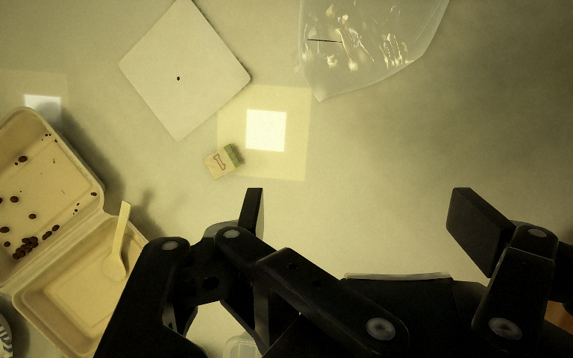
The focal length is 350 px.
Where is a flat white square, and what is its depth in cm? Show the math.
Position in the image: (185, 92)
Opposite edges: (150, 29), (216, 111)
Apparent size = √((216 - 150)² + (111 - 29)²) = 105 px
Actual size ≈ 12.2 cm
Depth = focal length · actual size / apparent size = 350 · 12.2 / 105 = 40.7 cm
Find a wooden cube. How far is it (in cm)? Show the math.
Position in the image: (224, 161)
Opposite edges: (208, 170), (236, 153)
Apparent size = √((236 - 208)² + (170 - 153)²) = 33 px
Actual size ≈ 4.1 cm
Depth = focal length · actual size / apparent size = 350 · 4.1 / 33 = 43.5 cm
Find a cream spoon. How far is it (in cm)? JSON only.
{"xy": [126, 207], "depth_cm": 41.6}
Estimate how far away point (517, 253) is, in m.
0.096
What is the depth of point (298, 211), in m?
0.445
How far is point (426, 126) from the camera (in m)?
0.404
